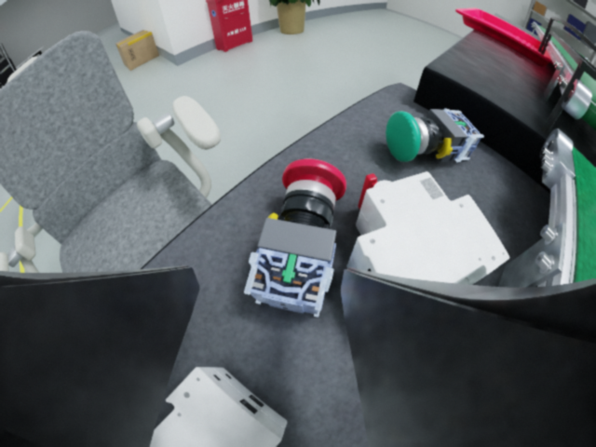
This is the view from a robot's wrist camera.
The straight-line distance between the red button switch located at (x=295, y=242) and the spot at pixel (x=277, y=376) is 7.1 centimeters.
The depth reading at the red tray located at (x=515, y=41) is 29.2 centimeters.
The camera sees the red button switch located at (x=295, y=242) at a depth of 12.3 centimeters.
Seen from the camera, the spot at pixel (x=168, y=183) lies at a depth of 55.1 centimeters.
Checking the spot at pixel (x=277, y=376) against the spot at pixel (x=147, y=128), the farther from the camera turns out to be the spot at pixel (x=147, y=128).
